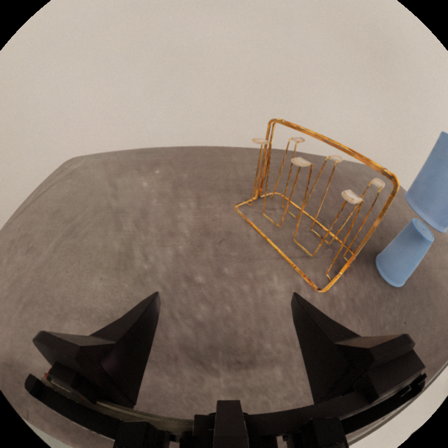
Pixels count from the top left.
how far sideways is the blue cup seen at (403, 251) from the tool tip
[A] left: 29.2 cm
[B] right: 29.2 cm
B
What advance is still needed to bring the fingertips level with the blue cup seen at (403, 251)?
[A] 2.6 cm
[B] 5.0 cm
[C] 18.7 cm
[D] 9.6 cm
D
Figure out the distance from the fingertips to the gold wire cup rack seen at (354, 197).
[A] 16.7 cm
[B] 10.8 cm
A
